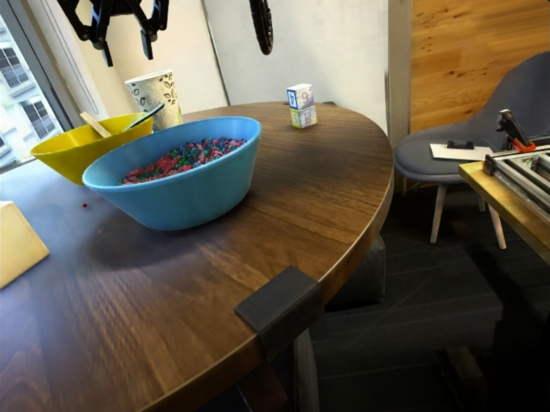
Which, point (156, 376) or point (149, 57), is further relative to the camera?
point (149, 57)

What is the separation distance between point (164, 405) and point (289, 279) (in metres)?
0.098

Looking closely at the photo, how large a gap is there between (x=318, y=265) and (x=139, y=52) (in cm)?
195.5

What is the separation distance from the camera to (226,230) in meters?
0.281

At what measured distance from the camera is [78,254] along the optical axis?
29.9 centimetres

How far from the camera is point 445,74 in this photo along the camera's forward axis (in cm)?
184.1

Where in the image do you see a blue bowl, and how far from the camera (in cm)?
[160,197], 24.7 cm

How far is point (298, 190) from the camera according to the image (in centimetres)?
31.8

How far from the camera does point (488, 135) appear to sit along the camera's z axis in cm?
167.7

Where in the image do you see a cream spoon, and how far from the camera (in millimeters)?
(96, 126), 534 millimeters

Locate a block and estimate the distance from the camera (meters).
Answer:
[308,119], 0.487 meters

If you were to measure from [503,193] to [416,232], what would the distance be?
127.7 cm

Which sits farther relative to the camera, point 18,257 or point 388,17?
point 388,17

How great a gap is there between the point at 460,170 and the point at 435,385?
81.4 centimetres

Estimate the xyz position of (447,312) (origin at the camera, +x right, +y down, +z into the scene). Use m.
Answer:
(0.737, 0.455, 1.336)

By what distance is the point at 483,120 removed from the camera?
5.581 ft

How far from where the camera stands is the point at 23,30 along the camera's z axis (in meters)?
1.384

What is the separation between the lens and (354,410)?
1077 millimetres

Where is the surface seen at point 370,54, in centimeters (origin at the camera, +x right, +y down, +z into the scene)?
(54.4, -86.2, 177.5)

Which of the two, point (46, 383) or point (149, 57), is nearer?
point (46, 383)
